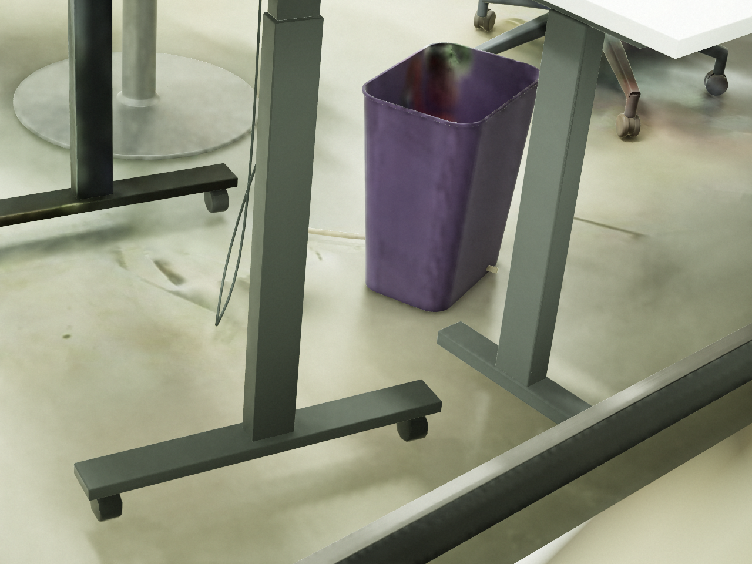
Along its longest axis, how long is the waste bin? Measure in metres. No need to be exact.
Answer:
0.5
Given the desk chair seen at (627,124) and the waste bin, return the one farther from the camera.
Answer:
desk chair
